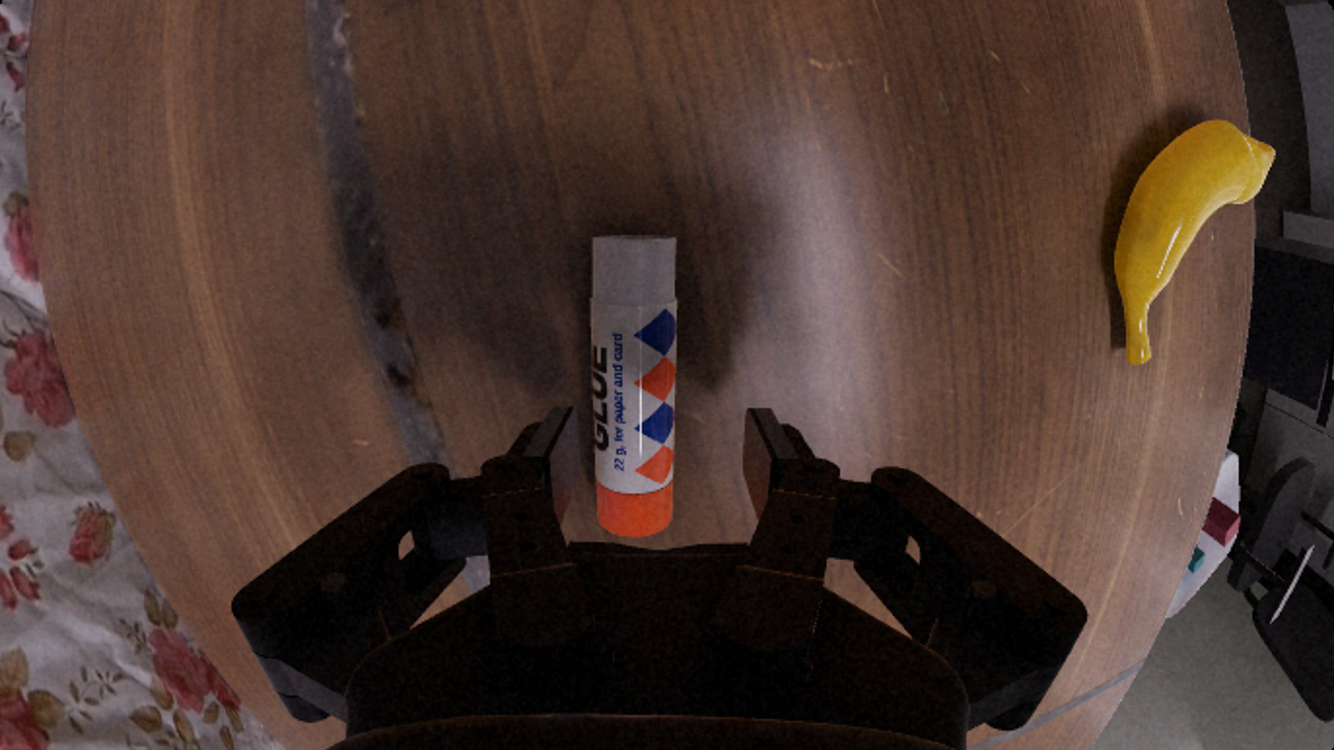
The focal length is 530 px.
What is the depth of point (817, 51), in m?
0.15
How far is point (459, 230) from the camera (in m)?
0.16
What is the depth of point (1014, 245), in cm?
16.9
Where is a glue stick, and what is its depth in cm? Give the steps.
Location: (632, 478)
Edges: (593, 385), (674, 385)
Apparent size = 674 − 593 = 81 px
Physical size ≈ 2.5 cm
Depth = focal length × physical size ÷ apparent size = 530 × 2.5 ÷ 81 = 16.4 cm
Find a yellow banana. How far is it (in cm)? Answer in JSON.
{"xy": [1196, 175], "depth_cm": 12.7}
